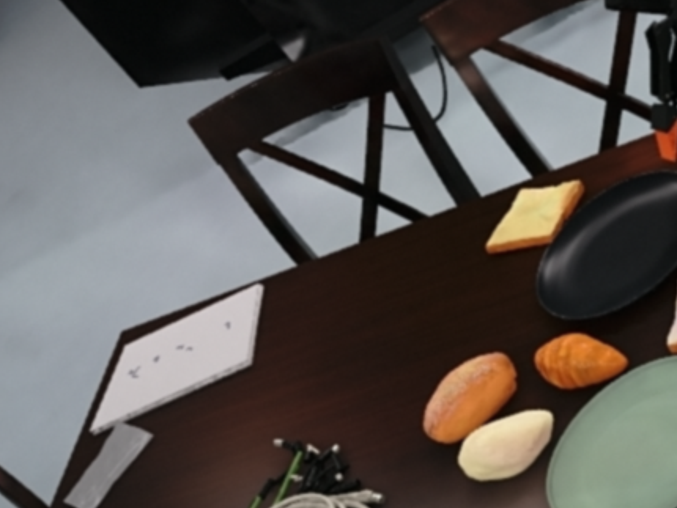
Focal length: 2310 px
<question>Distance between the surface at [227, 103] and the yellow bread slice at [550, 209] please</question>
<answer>approx. 0.75 meters</answer>
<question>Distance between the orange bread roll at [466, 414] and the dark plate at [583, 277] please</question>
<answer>approx. 0.25 meters</answer>
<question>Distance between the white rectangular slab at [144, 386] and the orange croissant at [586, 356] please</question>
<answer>approx. 0.91 meters</answer>
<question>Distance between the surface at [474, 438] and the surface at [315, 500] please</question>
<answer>approx. 0.27 meters</answer>
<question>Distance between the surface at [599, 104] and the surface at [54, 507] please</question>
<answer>approx. 1.79 meters</answer>
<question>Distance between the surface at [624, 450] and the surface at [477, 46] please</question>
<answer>approx. 0.95 meters</answer>
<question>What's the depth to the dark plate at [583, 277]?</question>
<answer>approx. 2.99 meters</answer>
